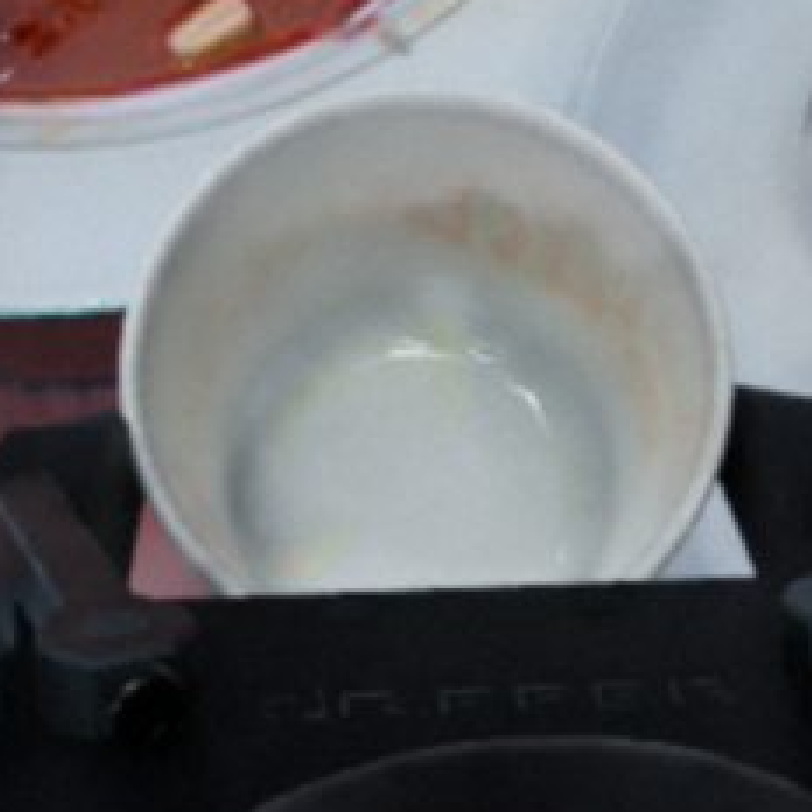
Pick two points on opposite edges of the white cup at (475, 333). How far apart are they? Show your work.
Actual size ~ 7.3 cm
Endpoints: (119, 348), (727, 324)
Size in the image = sqrt((727 - 119)**2 + (348 - 324)**2) = 608 px
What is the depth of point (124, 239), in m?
0.384
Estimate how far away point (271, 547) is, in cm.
25.6
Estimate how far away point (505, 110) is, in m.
0.219
